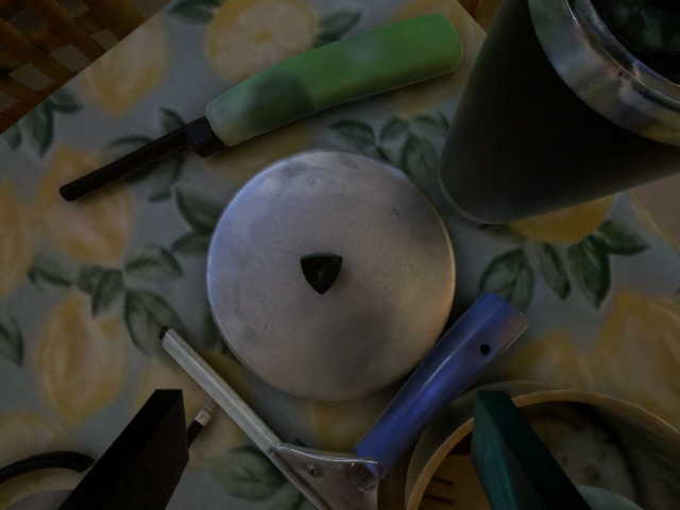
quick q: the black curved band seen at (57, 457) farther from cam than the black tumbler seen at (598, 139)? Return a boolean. True
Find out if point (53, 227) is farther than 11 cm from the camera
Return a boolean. True
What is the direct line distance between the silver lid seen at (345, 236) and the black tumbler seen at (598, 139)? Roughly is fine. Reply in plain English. It's about 14 cm.
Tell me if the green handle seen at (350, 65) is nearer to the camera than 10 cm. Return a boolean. False
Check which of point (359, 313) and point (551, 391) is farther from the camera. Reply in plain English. That's point (359, 313).
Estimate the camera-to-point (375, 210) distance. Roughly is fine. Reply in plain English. Point (375, 210) sits about 23 cm away.
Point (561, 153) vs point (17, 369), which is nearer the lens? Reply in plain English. Point (561, 153), by the look of it.
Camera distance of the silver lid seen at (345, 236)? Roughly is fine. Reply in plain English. Around 23 cm.
